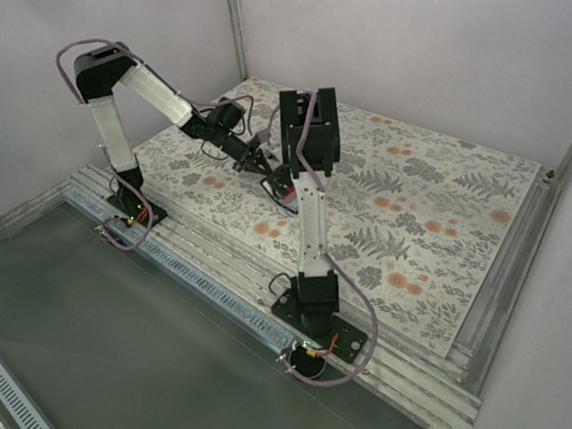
What's the range from the camera to the surface at 244,210? Use inches. Digits only.
=> 40.9
Tell me the distance from the camera to the surface at 154,268. Use inches. Digits only.
=> 38.4
Now find how far the surface at 345,207 is from the surface at 246,163. Use inches. Digits only.
=> 11.4
How far from the surface at 244,210 is the surface at 293,167? Use inches. Digits only.
=> 18.3
The surface at 345,207 or the surface at 348,303: which one is farther away from the camera?
=> surface at 345,207
Find the depth of the surface at 293,167. Use inches. Digits only.
=> 23.4
Is the surface at 154,213 less than 30 inches from the camera? Reply YES or NO.
=> NO.
Give me the depth of the surface at 246,163. Use inches. Digits only.
=> 40.1
